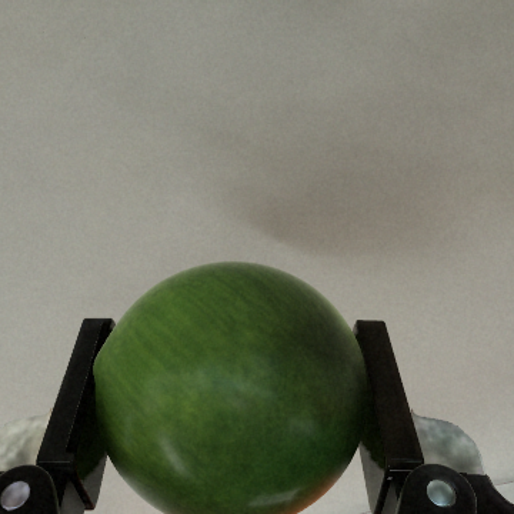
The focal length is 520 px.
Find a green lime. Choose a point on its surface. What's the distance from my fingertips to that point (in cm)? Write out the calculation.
Where the fingertips would meet: at (234, 329), depth ≈ 13.3 cm
Green lime: at (260, 351), depth ≈ 9.5 cm
Ahead = object depth - fingertip depth = 9.5 - 13.3 = -3.8 cm
Right of the fingertips ≈ 0.6 cm
Down from the fingertips ≈ -0.1 cm
Straight-line distance = √(ahead² + right² + down²) = √((-3.8)² + 0.6² + (-0.1)²) = 3.8 cm
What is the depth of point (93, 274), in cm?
18.7
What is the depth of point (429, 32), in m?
0.112
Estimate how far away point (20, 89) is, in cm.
12.4
